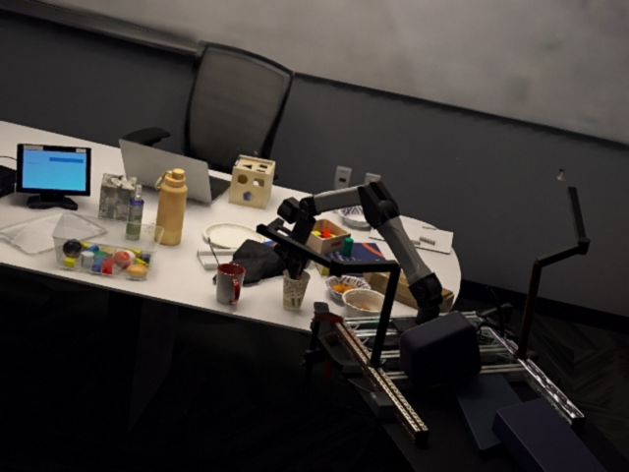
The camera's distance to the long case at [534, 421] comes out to 3.45m.
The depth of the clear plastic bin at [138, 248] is 4.38m.
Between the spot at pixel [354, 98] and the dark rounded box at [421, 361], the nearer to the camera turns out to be the dark rounded box at [421, 361].
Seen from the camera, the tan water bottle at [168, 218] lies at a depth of 4.47m.
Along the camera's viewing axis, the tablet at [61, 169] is 4.65m out.
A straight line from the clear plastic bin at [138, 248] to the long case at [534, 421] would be 1.53m long.
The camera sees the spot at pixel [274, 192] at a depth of 5.10m.
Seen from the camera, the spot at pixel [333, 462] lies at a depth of 4.87m.
